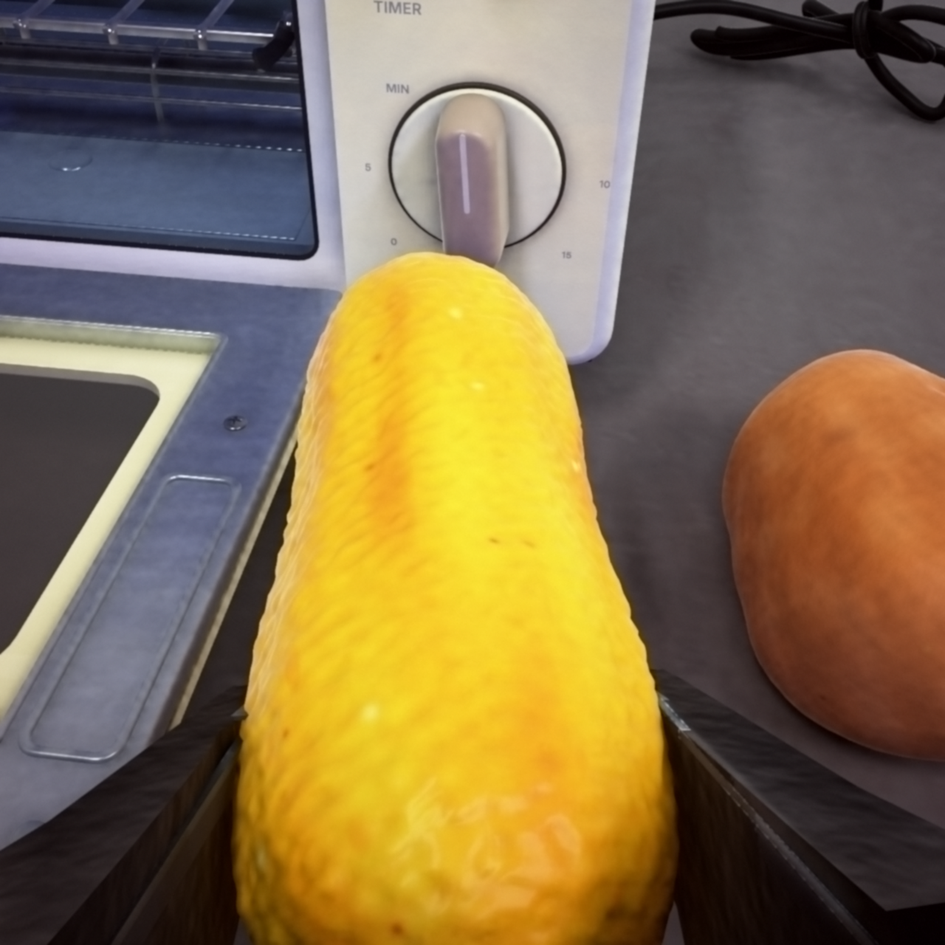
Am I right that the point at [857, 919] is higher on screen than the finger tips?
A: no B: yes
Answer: A
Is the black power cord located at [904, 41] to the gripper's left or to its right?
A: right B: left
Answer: A
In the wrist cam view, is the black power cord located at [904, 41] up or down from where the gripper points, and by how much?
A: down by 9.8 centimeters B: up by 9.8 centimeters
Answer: B
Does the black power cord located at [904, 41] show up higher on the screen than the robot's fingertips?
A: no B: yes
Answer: B
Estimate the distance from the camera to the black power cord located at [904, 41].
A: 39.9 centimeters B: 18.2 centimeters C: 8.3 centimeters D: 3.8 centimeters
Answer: A
